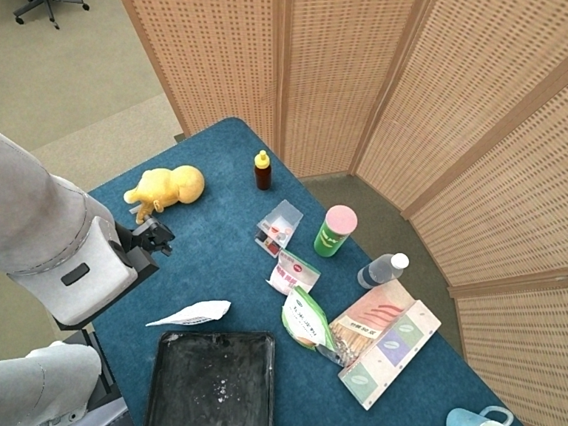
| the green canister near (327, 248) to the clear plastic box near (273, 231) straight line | 15.4 cm. |
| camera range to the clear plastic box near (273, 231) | 67.9 cm. |
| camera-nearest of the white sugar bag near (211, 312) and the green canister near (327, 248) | The white sugar bag. |
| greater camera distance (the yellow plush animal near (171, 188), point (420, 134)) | Point (420, 134). |
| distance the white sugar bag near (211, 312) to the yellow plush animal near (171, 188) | 39.7 cm. |
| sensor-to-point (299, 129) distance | 126.7 cm. |
